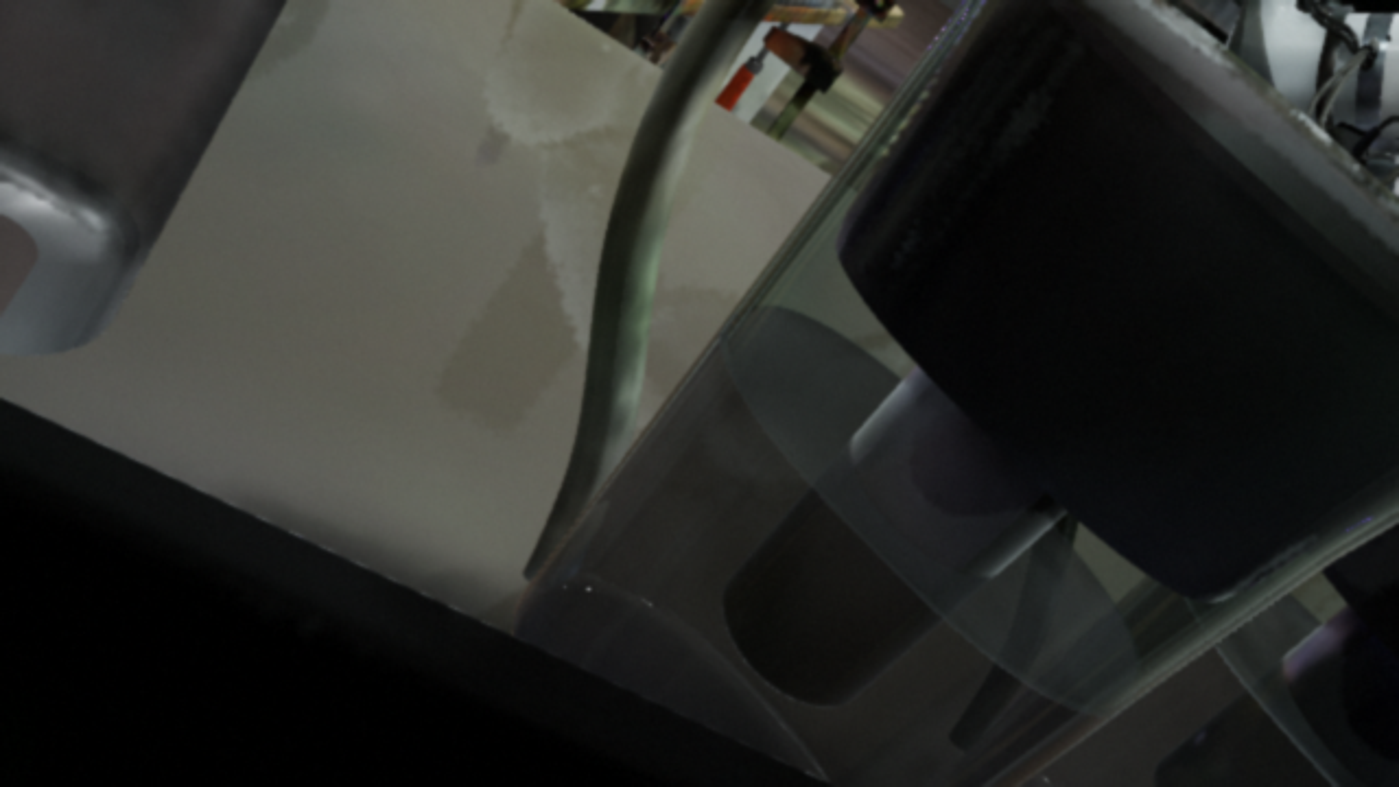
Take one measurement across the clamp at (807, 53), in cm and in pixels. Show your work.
True size ≈ 8.7 cm
Edge pixels: (774, 26), (837, 77)
Size in the image = √((837 - 774)² + (77 - 26)²) = 81 px
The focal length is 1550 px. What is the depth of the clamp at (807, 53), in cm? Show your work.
Depth = focal length · true size / size in the image = 1550 · 8.7 / 81 = 166.5 cm
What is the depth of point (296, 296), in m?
0.542
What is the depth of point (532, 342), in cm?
61.2
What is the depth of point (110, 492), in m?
0.283
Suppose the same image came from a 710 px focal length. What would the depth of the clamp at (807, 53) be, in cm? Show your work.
Depth = focal length · true size / size in the image = 710 · 8.7 / 81 = 76.3 cm
